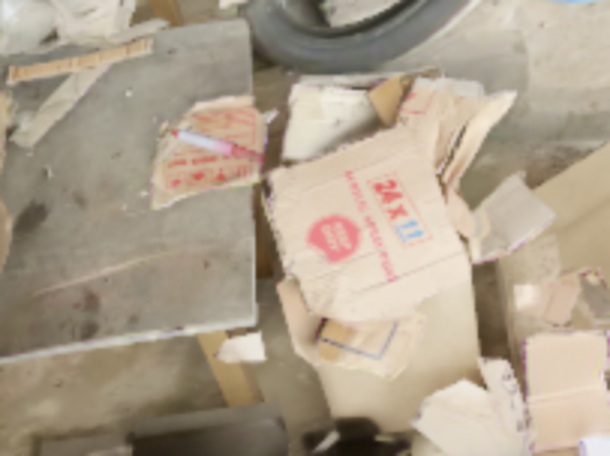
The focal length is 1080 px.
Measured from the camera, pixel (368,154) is 125 centimeters away.
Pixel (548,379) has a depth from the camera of 128 centimeters.
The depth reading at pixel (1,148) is 143 centimeters.
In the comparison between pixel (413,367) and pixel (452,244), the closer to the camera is pixel (452,244).
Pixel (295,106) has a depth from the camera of 136 centimeters.
